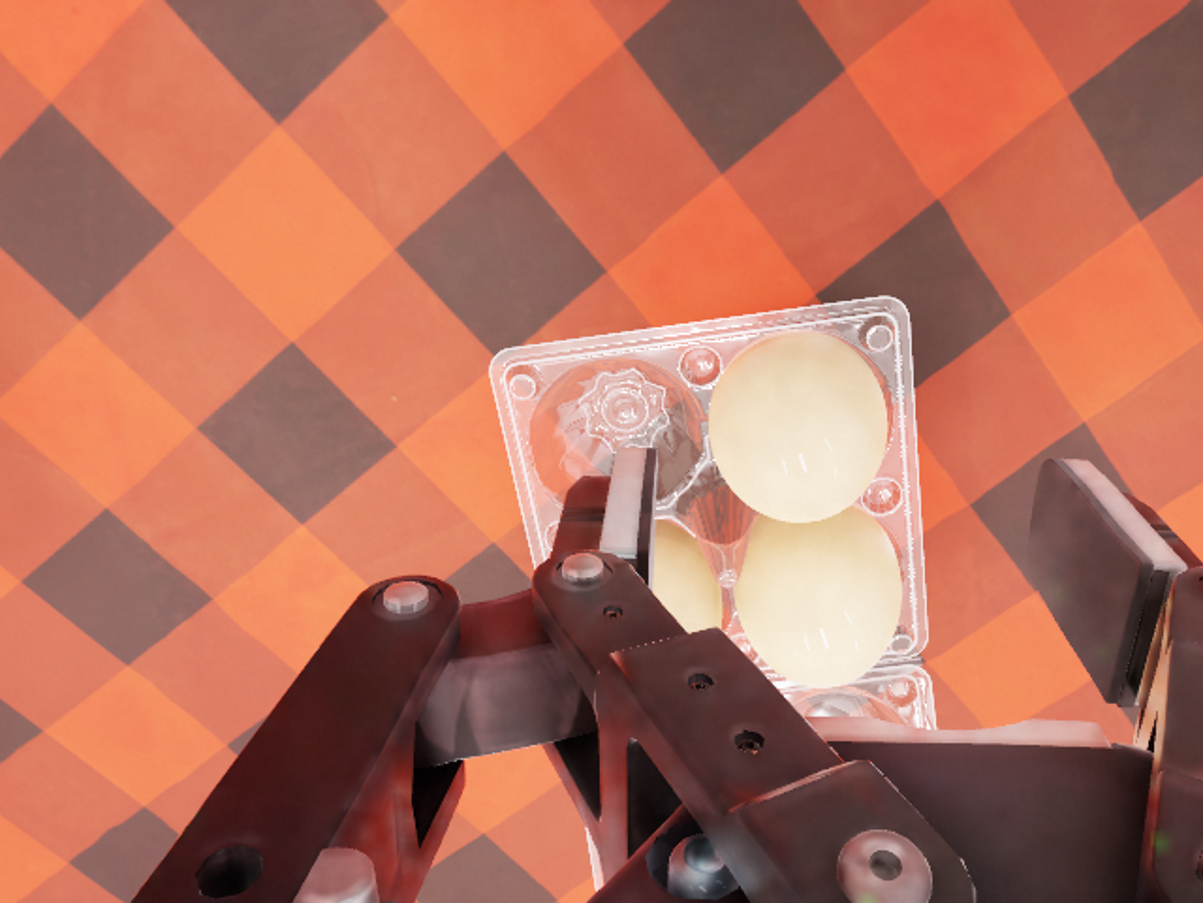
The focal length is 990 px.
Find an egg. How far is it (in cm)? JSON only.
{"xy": [801, 456], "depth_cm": 22.0}
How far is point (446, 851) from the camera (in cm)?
35.0
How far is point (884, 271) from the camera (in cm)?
27.2
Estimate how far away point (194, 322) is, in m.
0.274
